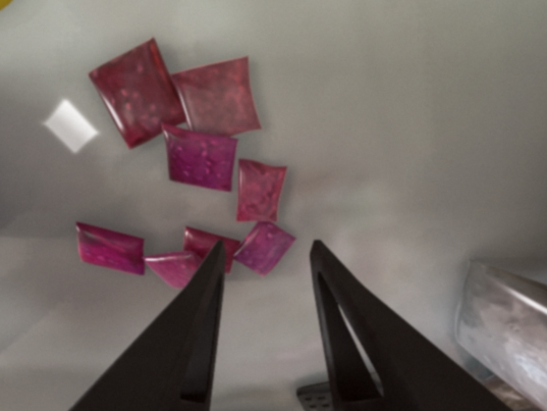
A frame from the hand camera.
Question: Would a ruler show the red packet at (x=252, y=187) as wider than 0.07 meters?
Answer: No.

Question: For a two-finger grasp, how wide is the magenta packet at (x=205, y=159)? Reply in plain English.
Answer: A grasp on the magenta packet at (x=205, y=159) requires a jaw opening of about 0.044 meters.

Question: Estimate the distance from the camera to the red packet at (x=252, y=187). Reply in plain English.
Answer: The distance between the lens and the red packet at (x=252, y=187) is 0.135 meters.

